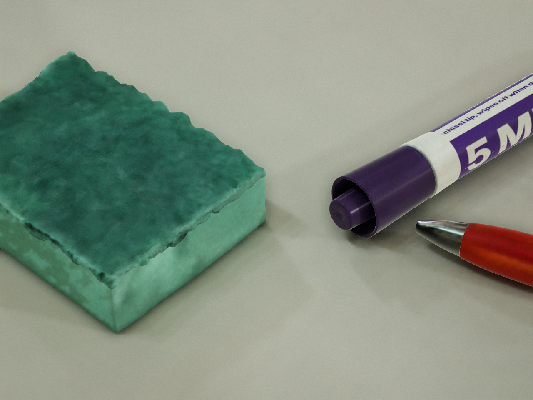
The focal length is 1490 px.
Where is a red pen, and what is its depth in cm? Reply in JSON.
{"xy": [501, 254], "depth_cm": 39.3}
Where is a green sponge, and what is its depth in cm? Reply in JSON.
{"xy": [128, 216], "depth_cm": 39.3}
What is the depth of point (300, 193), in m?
0.429
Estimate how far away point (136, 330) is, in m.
0.388
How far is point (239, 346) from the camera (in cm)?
38.3
